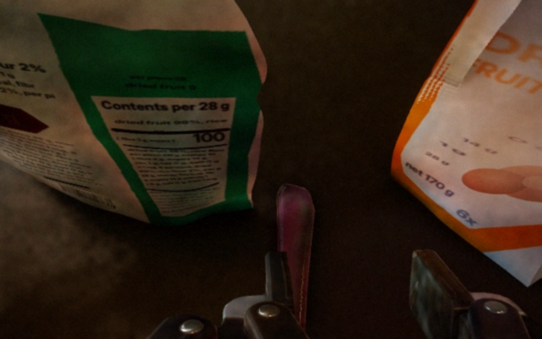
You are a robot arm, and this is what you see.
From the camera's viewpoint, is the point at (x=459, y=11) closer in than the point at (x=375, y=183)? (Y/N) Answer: N
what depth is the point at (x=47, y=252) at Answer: 30.0 centimetres
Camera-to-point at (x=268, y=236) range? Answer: 31.0 centimetres
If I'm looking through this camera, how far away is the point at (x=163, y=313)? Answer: 28.8 centimetres
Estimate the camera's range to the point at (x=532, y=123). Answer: 23.0 centimetres
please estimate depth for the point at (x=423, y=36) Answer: 38.0 centimetres
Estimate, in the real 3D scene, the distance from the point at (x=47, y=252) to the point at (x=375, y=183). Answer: 20.9 centimetres
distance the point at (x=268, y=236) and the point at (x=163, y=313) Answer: 7.6 centimetres
